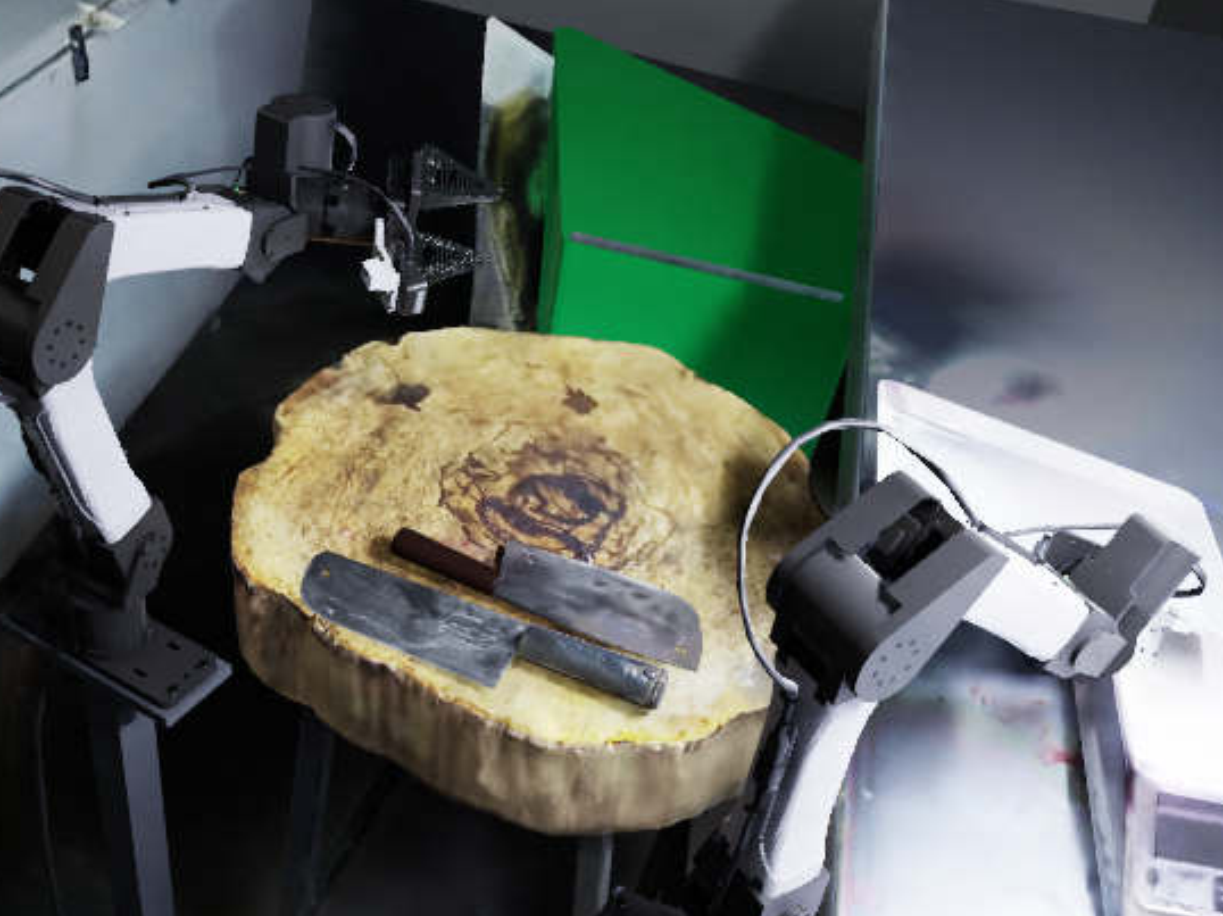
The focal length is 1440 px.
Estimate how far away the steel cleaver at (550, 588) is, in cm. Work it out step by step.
Real size ≈ 32.1 cm
Edge pixels: (394, 536), (702, 639)
Size in the image = √((702 - 394)² + (639 - 536)²) = 325 px
Depth = focal length · real size / size in the image = 1440 · 32.1 / 325 = 142.2 cm
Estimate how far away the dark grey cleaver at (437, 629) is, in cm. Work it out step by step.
Real size ≈ 37.0 cm
Edge pixels: (302, 582), (658, 706)
Size in the image = √((658 - 302)² + (706 - 582)²) = 377 px
Depth = focal length · real size / size in the image = 1440 · 37.0 / 377 = 141.3 cm
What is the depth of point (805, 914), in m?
1.02
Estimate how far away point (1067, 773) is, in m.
1.34
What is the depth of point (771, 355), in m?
2.93
